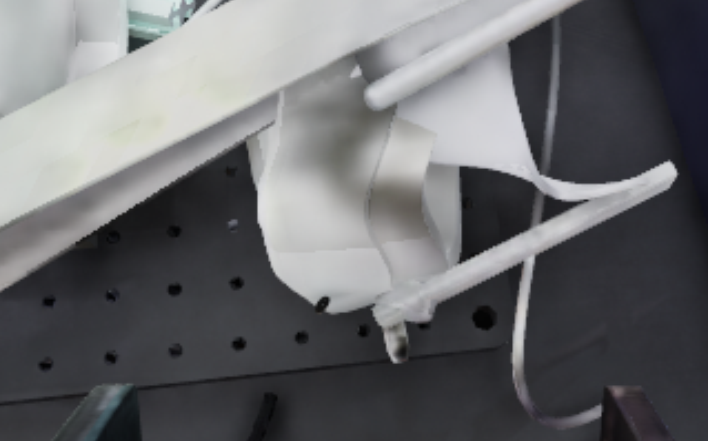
Distance of the spot at (460, 275) from the lens? Round it. Answer in a sentence.
The z-distance from the camera to the spot at (460, 275) is 27 centimetres.
What's the 3D distance the spot at (460, 275) to the spot at (129, 129)? Round it. Answer in a sentence.
In the real scene, the spot at (460, 275) and the spot at (129, 129) are separated by 12 centimetres, point to point.
Give me the depth of the spot at (72, 236). Round it. Answer in a sentence.
The spot at (72, 236) lies at roughly 25 centimetres from the camera.
farther from camera: the spot at (9, 324) than the spot at (36, 122)? (Y/N)
Y
depth from camera for the spot at (549, 309)
Round it. Answer in a sentence.
From the viewpoint of this photo, the spot at (549, 309) is 34 centimetres away.
